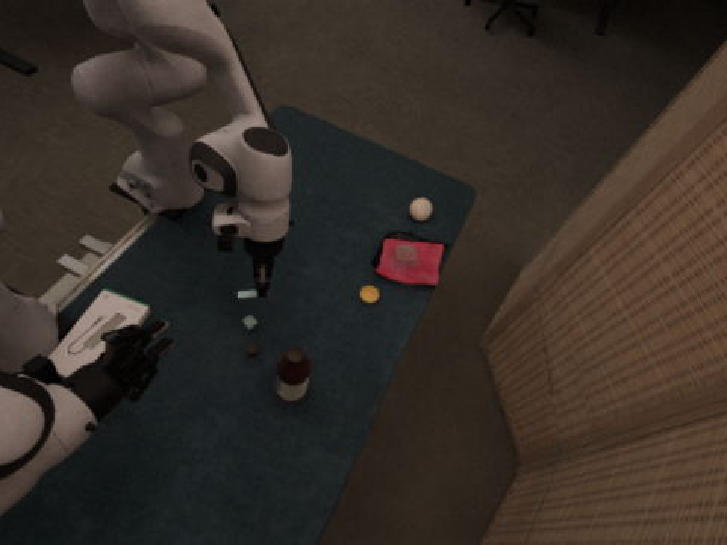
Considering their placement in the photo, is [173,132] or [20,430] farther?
[173,132]

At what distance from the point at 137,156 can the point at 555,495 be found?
1.466 m

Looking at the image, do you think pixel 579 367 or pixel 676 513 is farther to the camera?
pixel 579 367

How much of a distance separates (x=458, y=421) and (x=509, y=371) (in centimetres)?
28.4

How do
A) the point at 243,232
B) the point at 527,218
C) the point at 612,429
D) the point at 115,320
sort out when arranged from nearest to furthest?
the point at 243,232 → the point at 115,320 → the point at 612,429 → the point at 527,218

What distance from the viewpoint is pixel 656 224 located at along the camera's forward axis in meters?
0.998

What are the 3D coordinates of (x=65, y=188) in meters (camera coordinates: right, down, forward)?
(-1.387, -0.391, 1.995)

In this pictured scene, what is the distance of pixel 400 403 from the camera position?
170.5 centimetres

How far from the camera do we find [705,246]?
2.933 feet

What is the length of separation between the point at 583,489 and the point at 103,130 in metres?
2.568

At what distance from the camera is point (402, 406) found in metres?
1.699

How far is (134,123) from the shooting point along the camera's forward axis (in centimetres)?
88.5

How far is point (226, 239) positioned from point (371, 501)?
46.45 inches

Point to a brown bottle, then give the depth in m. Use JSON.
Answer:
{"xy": [288, 385], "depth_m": 0.807}

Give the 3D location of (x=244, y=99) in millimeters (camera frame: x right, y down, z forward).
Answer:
(-204, -297, 735)

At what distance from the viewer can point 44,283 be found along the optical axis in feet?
5.691

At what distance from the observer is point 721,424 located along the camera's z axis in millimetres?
841

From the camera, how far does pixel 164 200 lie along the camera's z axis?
3.563ft
